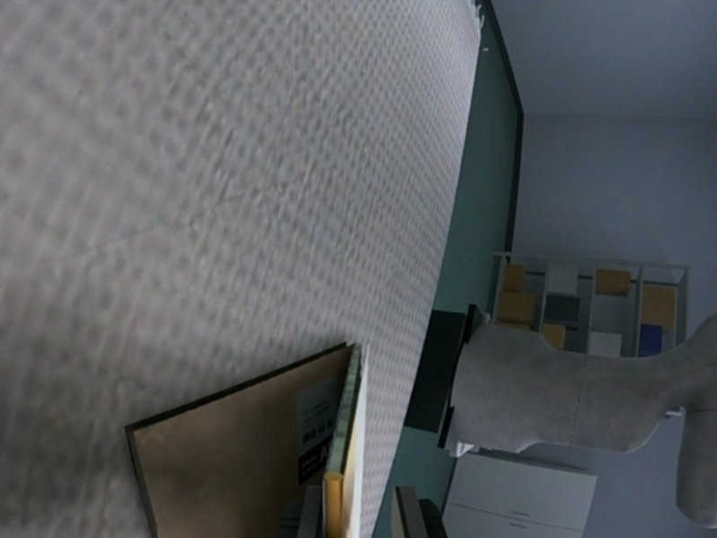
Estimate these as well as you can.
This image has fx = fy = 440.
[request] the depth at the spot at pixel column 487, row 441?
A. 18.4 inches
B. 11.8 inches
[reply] A
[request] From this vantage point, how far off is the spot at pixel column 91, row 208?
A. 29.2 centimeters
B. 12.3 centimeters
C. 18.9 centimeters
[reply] B
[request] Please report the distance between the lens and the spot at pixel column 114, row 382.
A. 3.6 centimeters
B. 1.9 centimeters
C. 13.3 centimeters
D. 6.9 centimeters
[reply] C
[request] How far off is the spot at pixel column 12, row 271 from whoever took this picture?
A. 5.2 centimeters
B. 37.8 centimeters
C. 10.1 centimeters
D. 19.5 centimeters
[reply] C
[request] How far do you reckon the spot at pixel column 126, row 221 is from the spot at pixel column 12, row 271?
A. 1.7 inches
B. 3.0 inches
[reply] A
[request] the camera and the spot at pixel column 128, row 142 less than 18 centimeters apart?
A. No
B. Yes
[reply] B
